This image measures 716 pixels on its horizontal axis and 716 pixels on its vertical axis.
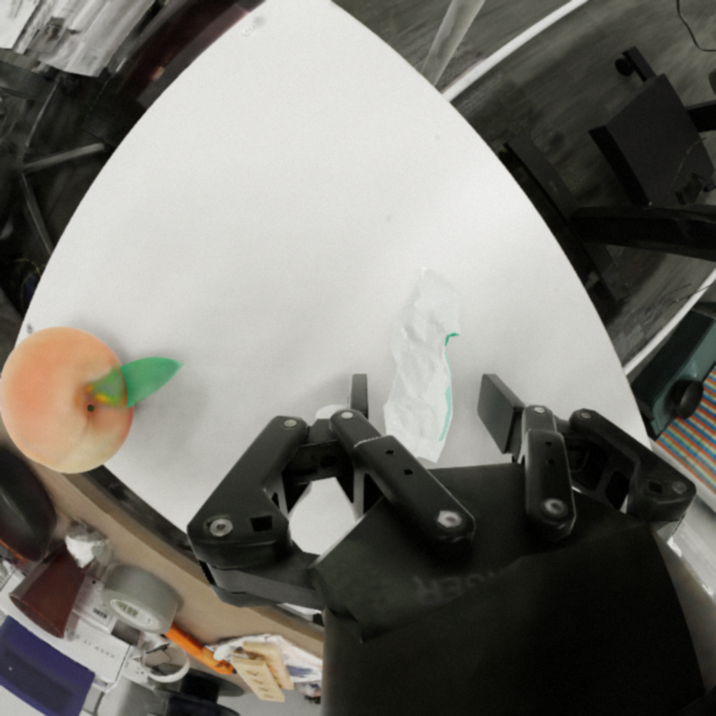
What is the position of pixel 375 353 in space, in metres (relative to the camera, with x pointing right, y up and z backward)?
(0.008, 0.002, -0.168)

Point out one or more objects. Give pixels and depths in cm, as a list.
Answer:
- stained white sheet [300,661]: 41.8 cm
- grey tape roll [150,599]: 31.6 cm
- peach [70,374]: 11.3 cm
- wooden block [270,664]: 40.2 cm
- dark red cup [51,612]: 22.7 cm
- crumpled plastic wrapper [425,327]: 14.9 cm

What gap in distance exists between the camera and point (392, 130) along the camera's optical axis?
133 millimetres

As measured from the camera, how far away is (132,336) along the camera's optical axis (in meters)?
0.162

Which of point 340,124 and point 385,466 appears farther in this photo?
point 340,124

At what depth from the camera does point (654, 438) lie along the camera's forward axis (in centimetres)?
104.6

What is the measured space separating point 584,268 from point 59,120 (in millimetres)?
1937

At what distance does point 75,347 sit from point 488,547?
6.65 inches

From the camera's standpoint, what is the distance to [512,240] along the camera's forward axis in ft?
0.493

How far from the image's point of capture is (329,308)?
16.0 cm

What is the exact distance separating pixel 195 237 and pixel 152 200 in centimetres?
3.1

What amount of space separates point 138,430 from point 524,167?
3.328ft

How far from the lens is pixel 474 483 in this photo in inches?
3.37

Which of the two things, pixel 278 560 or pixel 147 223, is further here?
pixel 147 223

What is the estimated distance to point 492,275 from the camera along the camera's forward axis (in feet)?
0.511

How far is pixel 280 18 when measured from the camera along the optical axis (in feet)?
0.360

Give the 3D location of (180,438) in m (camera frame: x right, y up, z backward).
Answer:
(-0.103, -0.047, -0.183)

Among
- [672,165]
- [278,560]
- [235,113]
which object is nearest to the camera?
[278,560]
